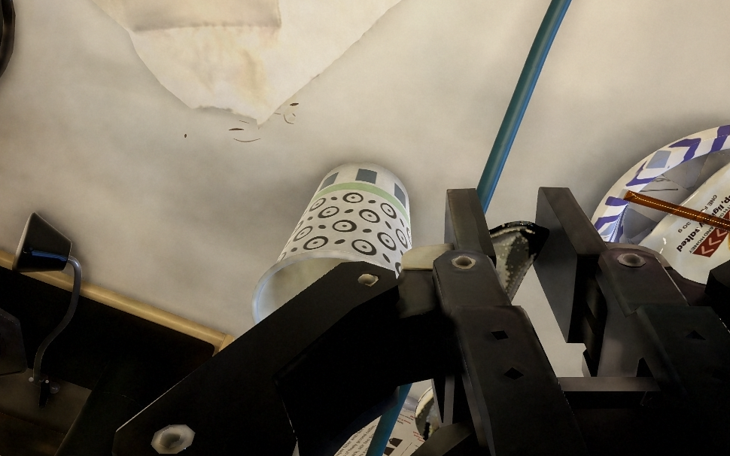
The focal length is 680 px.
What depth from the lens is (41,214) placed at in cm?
47.7

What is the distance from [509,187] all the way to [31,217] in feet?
1.056

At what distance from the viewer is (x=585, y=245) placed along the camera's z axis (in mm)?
138

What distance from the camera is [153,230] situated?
47.3 centimetres

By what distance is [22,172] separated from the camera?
18.00 inches

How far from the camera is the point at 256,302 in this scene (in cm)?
34.6

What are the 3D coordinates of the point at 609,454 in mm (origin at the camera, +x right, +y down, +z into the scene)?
(31, 29, 86)

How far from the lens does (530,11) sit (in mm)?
354

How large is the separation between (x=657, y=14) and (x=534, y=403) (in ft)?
1.049

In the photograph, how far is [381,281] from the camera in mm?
121

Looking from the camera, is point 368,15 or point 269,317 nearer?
point 269,317

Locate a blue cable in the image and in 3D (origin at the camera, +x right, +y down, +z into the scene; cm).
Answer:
(515, 117), at (6.8, -5.0, 30.6)

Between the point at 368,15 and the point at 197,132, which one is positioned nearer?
the point at 368,15

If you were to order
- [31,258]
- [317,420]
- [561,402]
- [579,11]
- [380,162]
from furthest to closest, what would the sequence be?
[31,258] → [380,162] → [579,11] → [317,420] → [561,402]

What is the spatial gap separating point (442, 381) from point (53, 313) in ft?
1.528

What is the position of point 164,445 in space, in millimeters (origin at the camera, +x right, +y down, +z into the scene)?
(-25, 27, 84)

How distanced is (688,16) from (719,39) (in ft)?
0.070

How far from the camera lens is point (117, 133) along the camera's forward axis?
429 millimetres

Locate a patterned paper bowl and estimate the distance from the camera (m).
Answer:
[605,215], 0.378 m
